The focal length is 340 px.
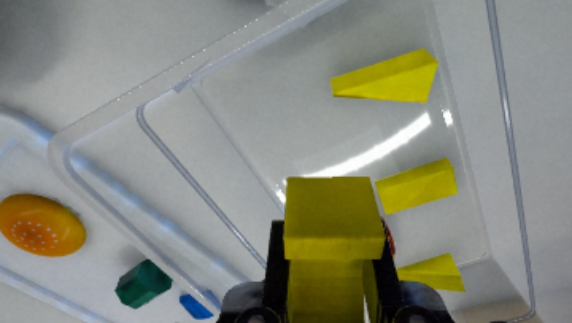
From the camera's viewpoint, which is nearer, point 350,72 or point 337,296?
point 337,296

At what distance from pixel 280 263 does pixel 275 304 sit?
14mm

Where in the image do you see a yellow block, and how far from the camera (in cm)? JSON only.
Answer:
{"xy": [423, 182], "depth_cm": 25.7}

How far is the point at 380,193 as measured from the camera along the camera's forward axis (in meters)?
0.265

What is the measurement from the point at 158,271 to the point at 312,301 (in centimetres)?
24.3

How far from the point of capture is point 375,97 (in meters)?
0.208

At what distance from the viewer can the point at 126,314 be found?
0.391 meters

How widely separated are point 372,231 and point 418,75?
0.137m

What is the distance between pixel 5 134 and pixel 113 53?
10.6 centimetres

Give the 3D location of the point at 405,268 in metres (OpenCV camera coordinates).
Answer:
(0.125, 0.110, 0.329)

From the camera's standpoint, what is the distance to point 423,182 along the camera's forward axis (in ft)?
0.844

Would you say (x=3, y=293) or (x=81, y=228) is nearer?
(x=81, y=228)

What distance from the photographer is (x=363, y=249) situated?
9.5 cm

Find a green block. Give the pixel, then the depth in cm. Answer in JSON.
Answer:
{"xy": [154, 282], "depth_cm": 31.3}

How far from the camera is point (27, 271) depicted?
0.353 metres

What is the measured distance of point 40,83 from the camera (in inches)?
9.81

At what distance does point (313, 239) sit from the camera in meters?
0.093

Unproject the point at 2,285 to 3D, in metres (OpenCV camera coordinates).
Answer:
(-0.305, 0.137, 0.377)

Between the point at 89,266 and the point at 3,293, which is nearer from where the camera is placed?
the point at 89,266
